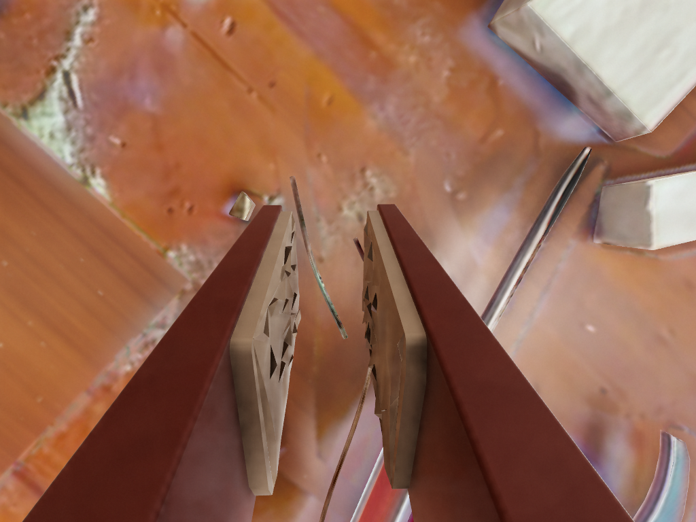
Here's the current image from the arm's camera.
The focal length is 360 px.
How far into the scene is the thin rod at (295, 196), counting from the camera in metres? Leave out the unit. 0.099
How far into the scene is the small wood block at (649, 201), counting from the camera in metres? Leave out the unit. 0.096
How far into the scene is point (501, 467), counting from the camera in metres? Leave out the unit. 0.021
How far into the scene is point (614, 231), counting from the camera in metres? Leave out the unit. 0.101
